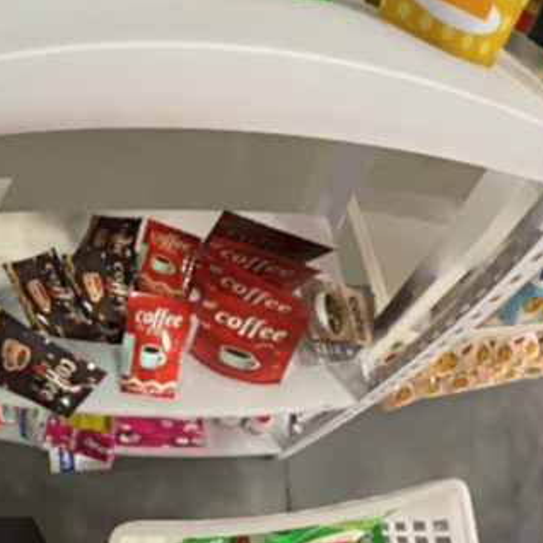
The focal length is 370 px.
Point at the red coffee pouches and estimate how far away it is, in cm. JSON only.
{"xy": [253, 253], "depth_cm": 42.3}
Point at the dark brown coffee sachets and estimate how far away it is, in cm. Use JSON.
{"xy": [50, 301], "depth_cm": 42.4}
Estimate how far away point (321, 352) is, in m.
0.49
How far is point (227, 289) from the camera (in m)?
0.45
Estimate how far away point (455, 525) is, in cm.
28.6
